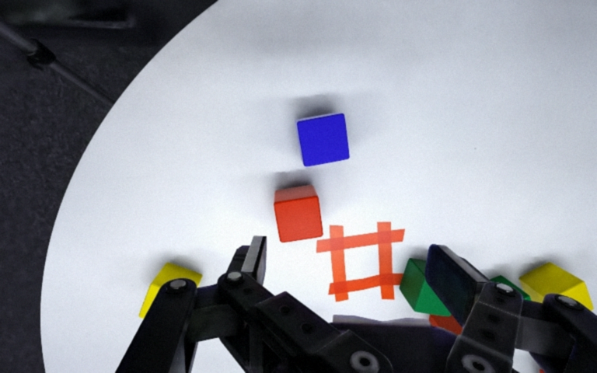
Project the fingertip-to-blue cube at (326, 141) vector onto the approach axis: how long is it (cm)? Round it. 16 centimetres.
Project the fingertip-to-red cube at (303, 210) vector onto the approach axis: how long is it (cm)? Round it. 15 centimetres.
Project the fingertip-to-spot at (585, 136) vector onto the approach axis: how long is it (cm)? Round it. 22 centimetres.
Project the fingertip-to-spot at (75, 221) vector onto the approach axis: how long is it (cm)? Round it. 19 centimetres.
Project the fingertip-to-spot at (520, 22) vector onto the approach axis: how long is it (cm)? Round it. 22 centimetres.
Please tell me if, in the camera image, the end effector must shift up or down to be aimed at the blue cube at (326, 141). Up.
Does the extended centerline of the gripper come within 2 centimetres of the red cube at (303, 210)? No.
